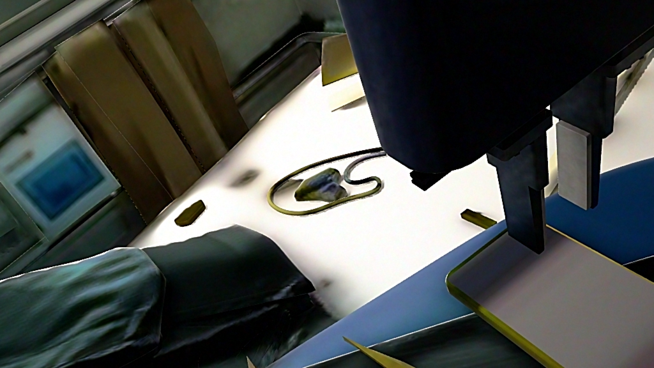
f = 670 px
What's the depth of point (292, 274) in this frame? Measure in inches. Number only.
23
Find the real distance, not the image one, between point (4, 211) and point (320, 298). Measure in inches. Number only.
22
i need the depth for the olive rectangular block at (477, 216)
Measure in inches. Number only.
24
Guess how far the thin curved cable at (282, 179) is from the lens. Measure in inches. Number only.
30
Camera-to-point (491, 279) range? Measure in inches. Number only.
14
